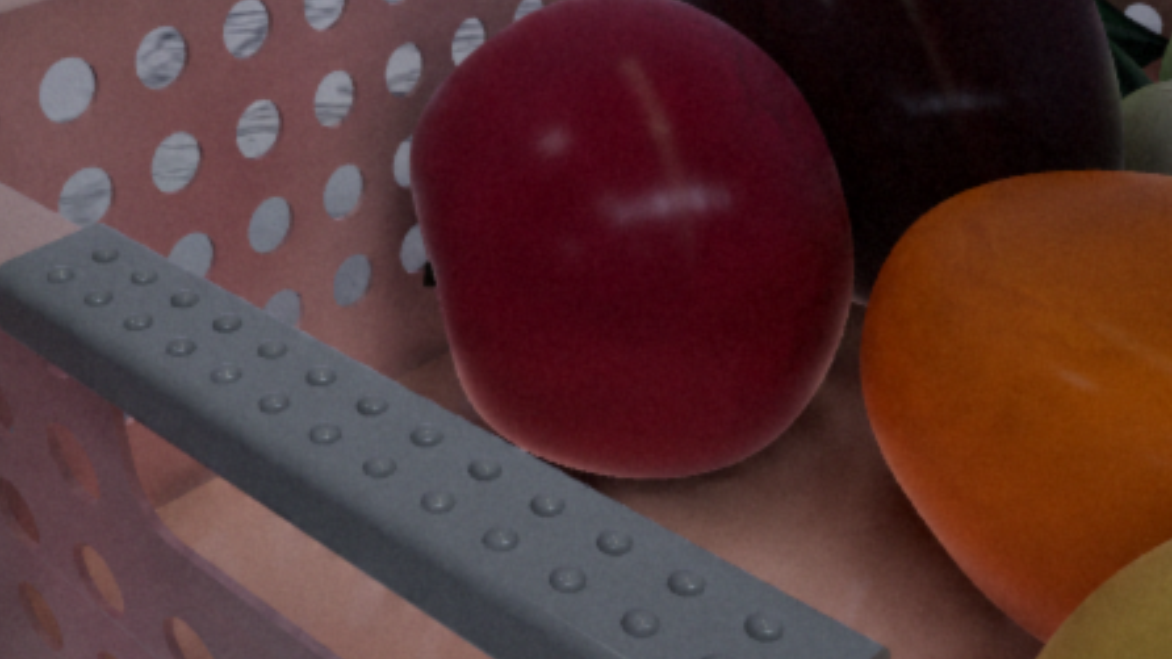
Exceeds 3 cm in width: the red fruit at (579, 221)? (yes/no)
Answer:
yes
What's the camera depth reading for the red fruit at (579, 221)?
Answer:
20.6 cm or so.
